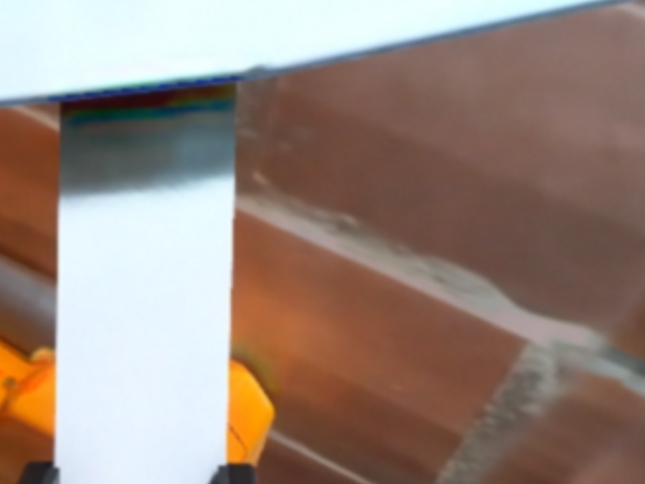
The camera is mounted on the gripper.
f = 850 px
Operator: which one closer to camera, point (147, 270) or point (633, 174)?
Robot: point (147, 270)
Operator: I wonder if point (244, 307) is further away from the camera than point (161, 258).
Robot: yes
Operator: farther from camera: point (143, 87) than point (433, 396)?
Robot: no
Operator: How far into the scene is point (536, 312), counting from the camera (mm)?
Robot: 375
